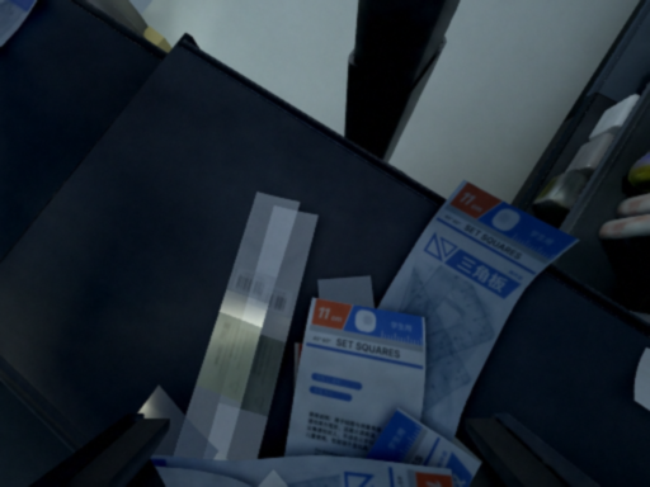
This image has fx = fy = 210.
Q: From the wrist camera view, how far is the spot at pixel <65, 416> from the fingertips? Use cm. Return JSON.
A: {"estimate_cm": 22.6}
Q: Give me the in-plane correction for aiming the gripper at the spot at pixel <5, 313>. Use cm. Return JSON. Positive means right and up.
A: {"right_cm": -25.8, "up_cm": 0.6}
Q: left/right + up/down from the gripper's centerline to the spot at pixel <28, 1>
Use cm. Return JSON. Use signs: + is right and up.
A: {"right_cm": -29.6, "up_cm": 30.8}
